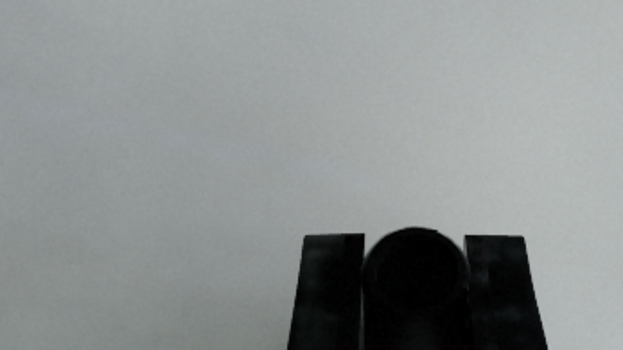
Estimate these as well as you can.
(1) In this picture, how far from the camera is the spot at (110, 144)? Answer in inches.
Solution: 12.8 inches from the camera.
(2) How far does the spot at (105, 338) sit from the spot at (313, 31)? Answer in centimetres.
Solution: About 12.1 centimetres apart.
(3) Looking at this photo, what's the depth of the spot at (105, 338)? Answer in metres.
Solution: Depth: 0.315 metres.
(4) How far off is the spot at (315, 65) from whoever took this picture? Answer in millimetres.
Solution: I'd estimate 323 millimetres.
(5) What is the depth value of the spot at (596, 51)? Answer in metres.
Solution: About 0.313 metres from the camera.
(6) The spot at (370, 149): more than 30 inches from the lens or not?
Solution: No
